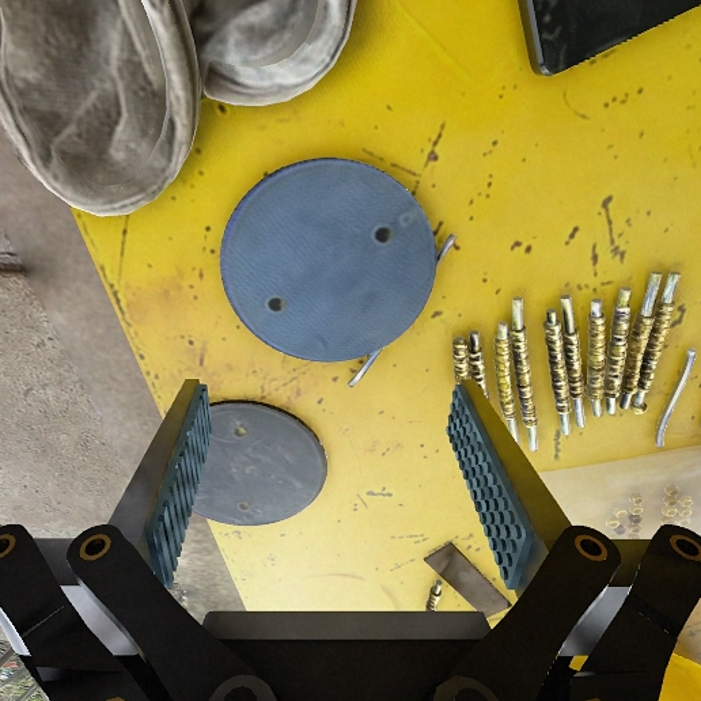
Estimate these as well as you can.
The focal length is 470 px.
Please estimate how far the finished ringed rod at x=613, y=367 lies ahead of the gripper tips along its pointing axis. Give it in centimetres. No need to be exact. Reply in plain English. Projected onto the approach axis, the distance from the fingertips to the finished ringed rod at x=613, y=367 comes to 3 cm.
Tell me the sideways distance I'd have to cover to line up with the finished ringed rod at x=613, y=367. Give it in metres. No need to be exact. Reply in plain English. In the left-right direction, the finished ringed rod at x=613, y=367 is displaced from the claw by 0.13 m right.
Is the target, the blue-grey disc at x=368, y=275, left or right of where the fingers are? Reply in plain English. The blue-grey disc at x=368, y=275 is positioned to the gripper's right.
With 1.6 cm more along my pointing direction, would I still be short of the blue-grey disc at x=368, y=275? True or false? True.
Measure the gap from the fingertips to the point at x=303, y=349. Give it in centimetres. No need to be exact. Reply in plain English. The point at x=303, y=349 sits 3 cm from the gripper's fingertips.
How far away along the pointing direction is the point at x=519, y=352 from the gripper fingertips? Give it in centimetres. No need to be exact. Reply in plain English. In the gripper's forward direction, the gap from the tips to the point at x=519, y=352 measures 3 cm.
